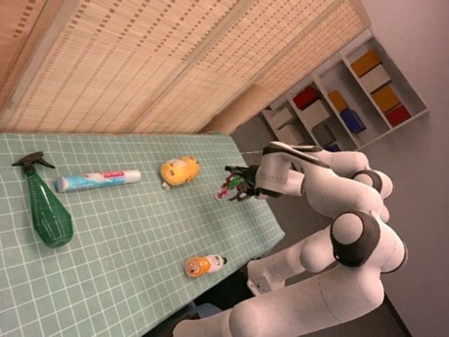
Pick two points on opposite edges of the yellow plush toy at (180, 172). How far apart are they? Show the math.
Actual size ~ 10.7 cm
Edge pixels: (176, 158), (183, 182)
Size in pixels = sqrt((183 - 176)**2 + (182 - 158)**2) = 25 px
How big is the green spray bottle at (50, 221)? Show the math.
Actual size ~ 18.6 cm
Edge pixels: (45, 184), (55, 248)
Size in pixels = sqrt((55 - 45)**2 + (248 - 184)**2) = 65 px
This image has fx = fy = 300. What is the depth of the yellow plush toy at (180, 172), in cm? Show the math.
Distance from the camera = focal length * actual size / size in pixels = 300 * 10.7 / 25 = 128.4 cm
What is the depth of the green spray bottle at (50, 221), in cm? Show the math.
Distance from the camera = focal length * actual size / size in pixels = 300 * 18.6 / 65 = 85.8 cm
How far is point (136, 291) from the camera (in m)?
0.953
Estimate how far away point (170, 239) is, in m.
1.158
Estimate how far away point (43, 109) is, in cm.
92.5
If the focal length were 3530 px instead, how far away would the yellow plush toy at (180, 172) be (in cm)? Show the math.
Distance from the camera = focal length * actual size / size in pixels = 3530 * 10.7 / 25 = 1510.8 cm
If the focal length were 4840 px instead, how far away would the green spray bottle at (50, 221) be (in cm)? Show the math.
Distance from the camera = focal length * actual size / size in pixels = 4840 * 18.6 / 65 = 1385.0 cm
